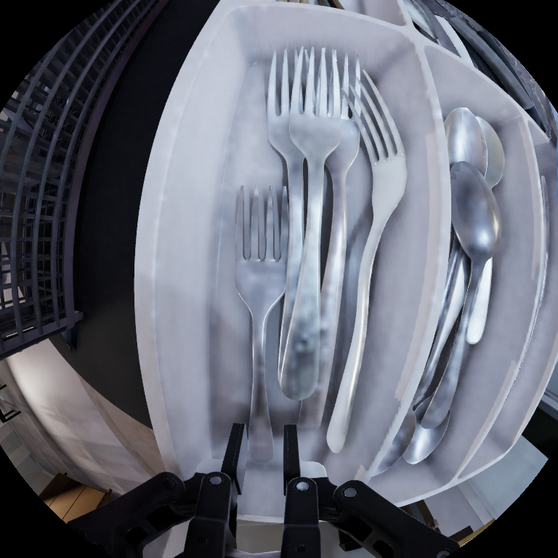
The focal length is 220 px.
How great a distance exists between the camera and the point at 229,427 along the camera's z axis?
11.4 cm

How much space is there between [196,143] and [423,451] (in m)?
0.228

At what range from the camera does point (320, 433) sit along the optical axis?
0.115m

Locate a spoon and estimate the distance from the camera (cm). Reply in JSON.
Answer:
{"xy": [476, 206], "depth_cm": 7.8}

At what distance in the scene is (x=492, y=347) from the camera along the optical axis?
91 millimetres

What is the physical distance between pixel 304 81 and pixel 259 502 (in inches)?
9.73

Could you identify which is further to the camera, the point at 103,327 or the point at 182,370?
the point at 103,327

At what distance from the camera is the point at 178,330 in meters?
0.076

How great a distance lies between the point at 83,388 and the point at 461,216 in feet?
5.724

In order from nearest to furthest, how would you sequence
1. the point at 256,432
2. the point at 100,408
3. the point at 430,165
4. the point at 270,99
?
the point at 430,165 → the point at 270,99 → the point at 256,432 → the point at 100,408

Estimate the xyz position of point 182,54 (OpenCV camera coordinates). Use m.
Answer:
(-0.066, -0.153, 0.086)

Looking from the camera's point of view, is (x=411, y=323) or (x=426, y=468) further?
(x=426, y=468)

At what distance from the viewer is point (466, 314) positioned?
9.4cm

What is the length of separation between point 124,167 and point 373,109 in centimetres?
13.5

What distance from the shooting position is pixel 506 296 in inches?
3.36

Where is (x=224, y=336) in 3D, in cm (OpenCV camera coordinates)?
(-2.7, 2.9, 10.6)

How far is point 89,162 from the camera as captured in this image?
0.312 ft

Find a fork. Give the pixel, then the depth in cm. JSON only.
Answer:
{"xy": [264, 277], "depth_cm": 10.0}

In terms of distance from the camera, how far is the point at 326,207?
0.098 m
